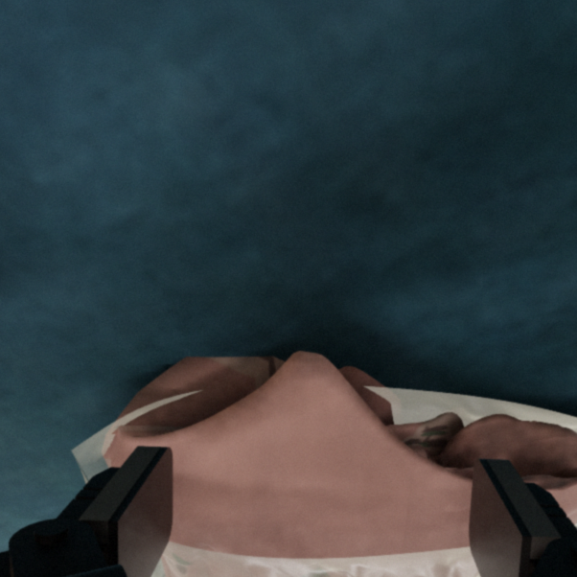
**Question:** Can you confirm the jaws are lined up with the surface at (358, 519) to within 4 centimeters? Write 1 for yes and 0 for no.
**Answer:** 1

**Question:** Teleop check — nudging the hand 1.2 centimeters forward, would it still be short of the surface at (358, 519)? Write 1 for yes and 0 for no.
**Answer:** 1

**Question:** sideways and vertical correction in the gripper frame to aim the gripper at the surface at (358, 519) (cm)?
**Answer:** right by 1 centimeter / down by 2 centimeters

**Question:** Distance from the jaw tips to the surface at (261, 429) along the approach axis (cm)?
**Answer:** 2 centimeters

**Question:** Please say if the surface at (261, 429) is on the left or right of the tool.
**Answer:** left

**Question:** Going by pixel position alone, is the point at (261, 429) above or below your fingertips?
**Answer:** above

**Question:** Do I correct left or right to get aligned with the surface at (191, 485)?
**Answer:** left

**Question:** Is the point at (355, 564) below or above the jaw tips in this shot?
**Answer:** below

